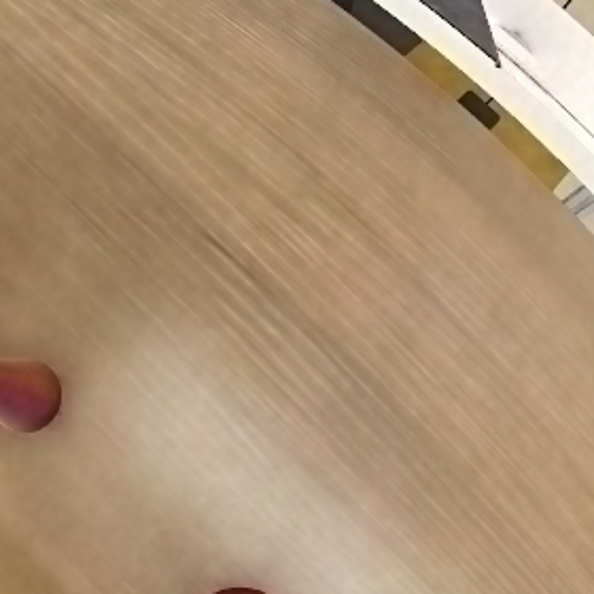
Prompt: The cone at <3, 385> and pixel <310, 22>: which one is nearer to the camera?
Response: Of the cone at <3, 385> and pixel <310, 22>, the camera is closer to the cone at <3, 385>.

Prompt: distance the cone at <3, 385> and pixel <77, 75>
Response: The distance separating the cone at <3, 385> and pixel <77, 75> is roughly 133 mm.

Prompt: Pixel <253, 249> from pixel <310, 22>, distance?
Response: The actual distance between pixel <253, 249> and pixel <310, 22> is close to 103 mm.

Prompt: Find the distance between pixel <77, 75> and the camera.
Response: Along the camera's viewing axis, pixel <77, 75> is 236 mm out.

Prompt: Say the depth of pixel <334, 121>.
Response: Pixel <334, 121> sits 242 mm from the camera.

